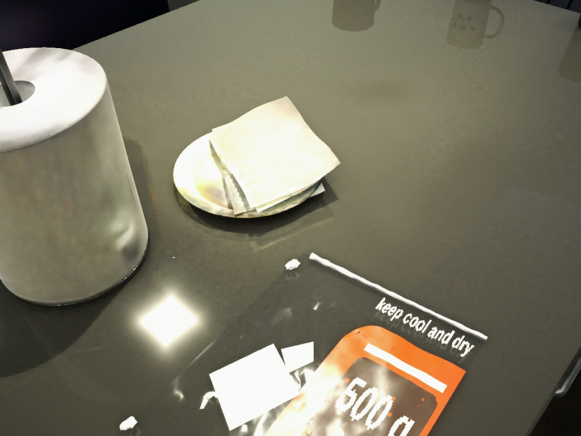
- Need to know if the spot at pixel (236,156) is further from the camera than the spot at pixel (325,361).
- Yep.
- Tell me by how much the napkins seen at (291,160) is farther from the camera than the spot at pixel (12,142). Tell me briefly.
- Around 26.0 cm, I think.
- What depth does the camera see the spot at pixel (328,416) at? Tell me briefly.
- Looks like 47.2 cm.
